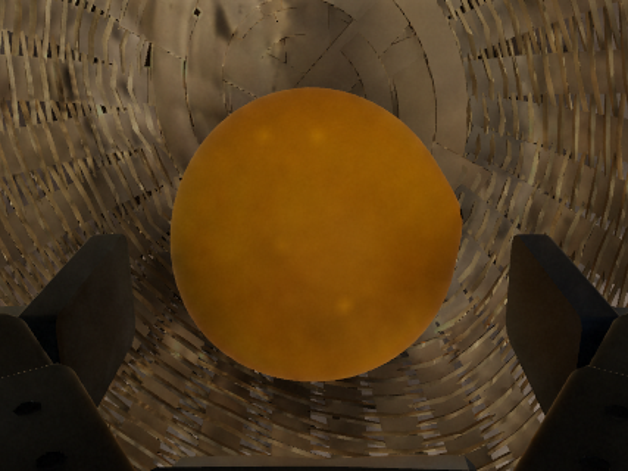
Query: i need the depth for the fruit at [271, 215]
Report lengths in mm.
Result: The fruit at [271, 215] sits about 120 mm away.
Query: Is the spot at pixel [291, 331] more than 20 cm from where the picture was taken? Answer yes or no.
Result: no
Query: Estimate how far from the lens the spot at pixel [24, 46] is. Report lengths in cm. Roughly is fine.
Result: Close to 15 cm.
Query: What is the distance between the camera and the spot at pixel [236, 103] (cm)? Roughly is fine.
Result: The spot at pixel [236, 103] sits about 16 cm away.
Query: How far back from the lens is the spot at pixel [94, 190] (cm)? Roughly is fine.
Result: 16 cm.
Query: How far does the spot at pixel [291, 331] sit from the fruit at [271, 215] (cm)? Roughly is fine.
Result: Close to 2 cm.
